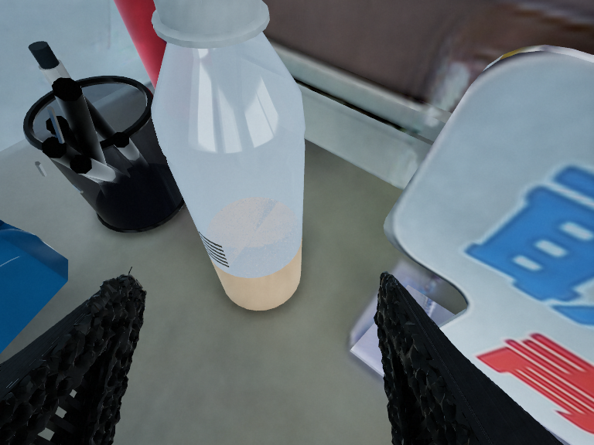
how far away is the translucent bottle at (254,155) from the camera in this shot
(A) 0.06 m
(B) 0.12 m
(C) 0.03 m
B

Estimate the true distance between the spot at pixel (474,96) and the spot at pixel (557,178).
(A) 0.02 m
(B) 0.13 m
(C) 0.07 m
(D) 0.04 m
D

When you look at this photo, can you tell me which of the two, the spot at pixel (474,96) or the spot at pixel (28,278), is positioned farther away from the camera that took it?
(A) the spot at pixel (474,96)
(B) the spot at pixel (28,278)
B

